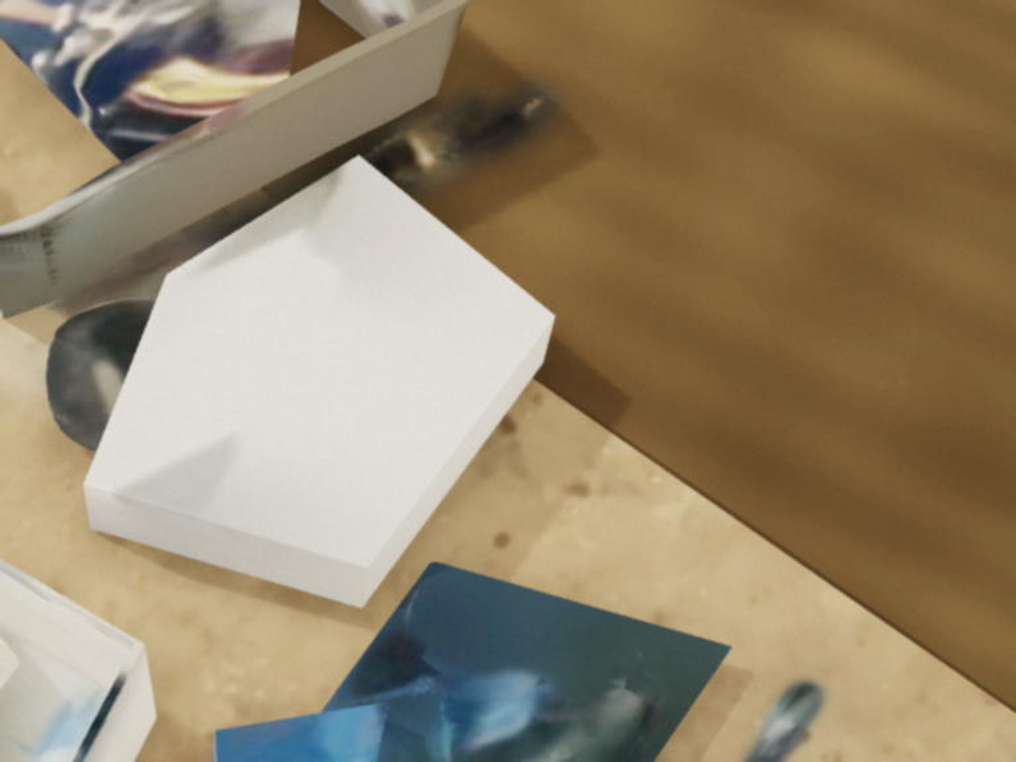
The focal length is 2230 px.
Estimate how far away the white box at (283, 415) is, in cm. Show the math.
Actual size ≈ 12.4 cm
Edges: (181, 554), (431, 215)
Size in the image = √((431 - 181)² + (554 - 215)²) = 421 px
Distance from the camera = focal length · actual size / size in the image = 2230 · 12.4 / 421 = 65.7 cm
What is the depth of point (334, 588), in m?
0.63
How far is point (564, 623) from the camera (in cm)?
62.5
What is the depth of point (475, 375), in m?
0.64
